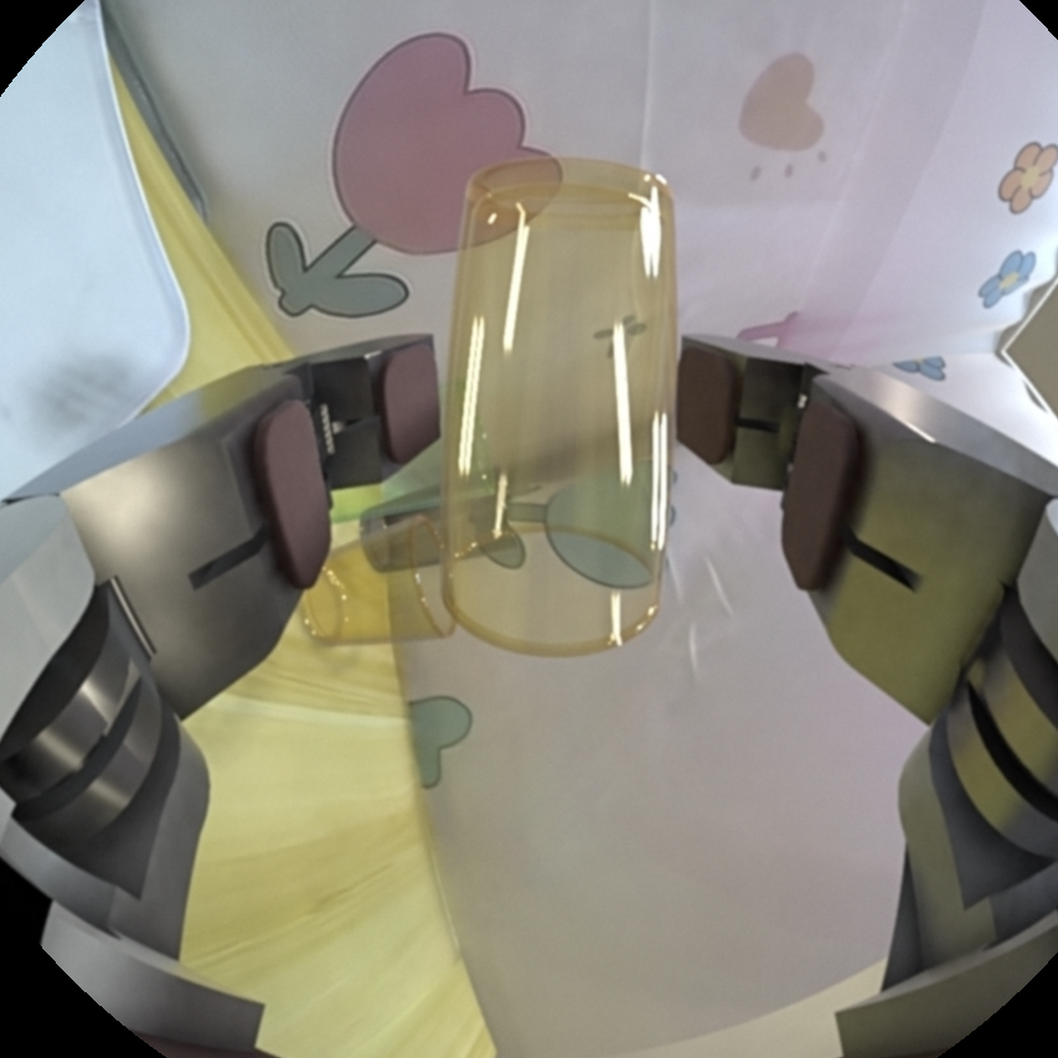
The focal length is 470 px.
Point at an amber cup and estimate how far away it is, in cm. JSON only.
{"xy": [548, 329], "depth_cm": 10.5}
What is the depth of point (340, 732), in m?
0.263
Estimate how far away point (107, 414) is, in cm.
12.9
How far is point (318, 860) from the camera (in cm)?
18.1
